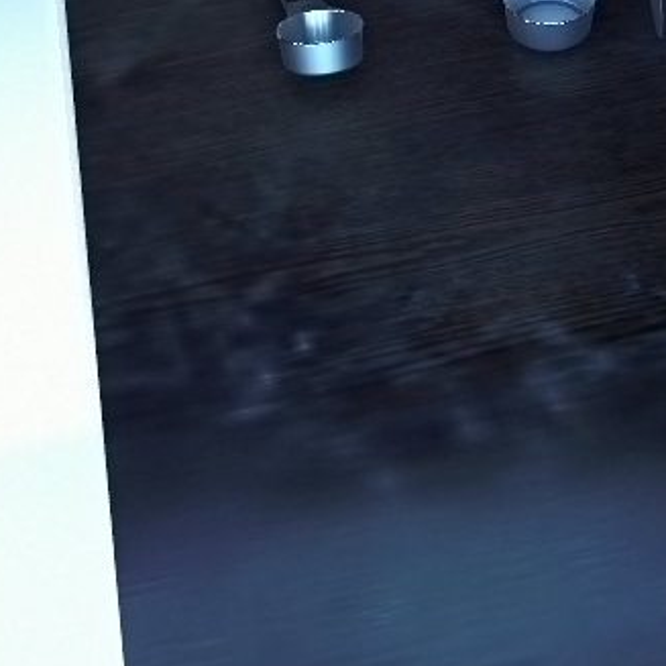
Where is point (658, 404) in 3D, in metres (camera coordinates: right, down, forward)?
(0.205, 0.045, 2.836)

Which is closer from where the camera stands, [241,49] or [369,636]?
[369,636]

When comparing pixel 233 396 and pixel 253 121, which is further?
pixel 253 121

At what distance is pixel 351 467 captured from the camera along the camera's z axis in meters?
2.805

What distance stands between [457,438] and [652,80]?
36.3 centimetres

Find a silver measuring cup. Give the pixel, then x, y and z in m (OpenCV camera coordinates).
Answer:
(306,23), at (-0.018, -0.213, 3.083)

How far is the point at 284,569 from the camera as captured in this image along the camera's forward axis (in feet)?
9.006

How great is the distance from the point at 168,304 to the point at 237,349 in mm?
62

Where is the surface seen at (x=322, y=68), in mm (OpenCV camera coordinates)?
(-7, -179, 3040)

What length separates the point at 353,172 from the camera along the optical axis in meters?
3.000

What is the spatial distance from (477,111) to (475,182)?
0.071 meters

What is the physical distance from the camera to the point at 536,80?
3060mm

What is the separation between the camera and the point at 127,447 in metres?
2.823

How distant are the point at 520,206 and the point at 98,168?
285mm

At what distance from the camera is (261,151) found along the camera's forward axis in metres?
3.017

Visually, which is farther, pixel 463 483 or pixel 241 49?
pixel 241 49

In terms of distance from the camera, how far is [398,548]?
9.037 feet

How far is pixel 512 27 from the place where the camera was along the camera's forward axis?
10.107 feet
